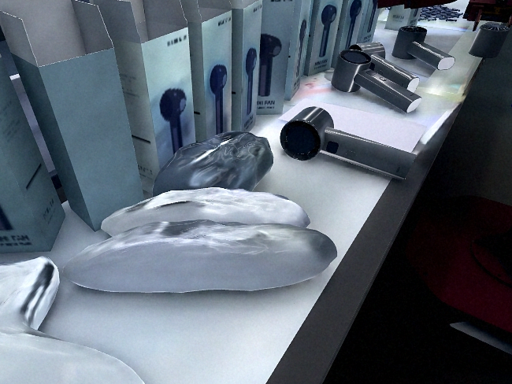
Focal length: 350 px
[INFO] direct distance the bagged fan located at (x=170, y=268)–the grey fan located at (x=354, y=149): 30.4 centimeters
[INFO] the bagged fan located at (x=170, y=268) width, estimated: 6.3 centimeters
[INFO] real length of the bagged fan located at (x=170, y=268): 23.7 centimeters
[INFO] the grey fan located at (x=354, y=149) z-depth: 45.7 centimeters
